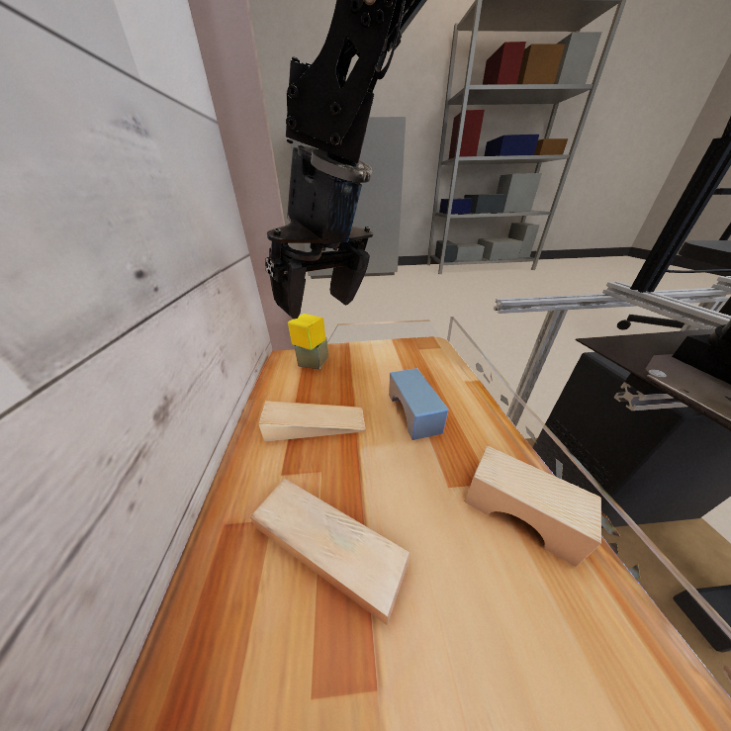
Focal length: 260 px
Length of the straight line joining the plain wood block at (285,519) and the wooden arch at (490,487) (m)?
0.122
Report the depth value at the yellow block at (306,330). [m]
0.272
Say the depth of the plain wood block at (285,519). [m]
0.151
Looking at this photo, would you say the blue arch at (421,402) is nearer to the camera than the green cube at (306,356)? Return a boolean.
true
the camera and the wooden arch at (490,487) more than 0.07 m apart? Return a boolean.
true
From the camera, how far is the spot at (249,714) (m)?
0.104
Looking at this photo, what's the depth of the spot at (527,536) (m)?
0.158
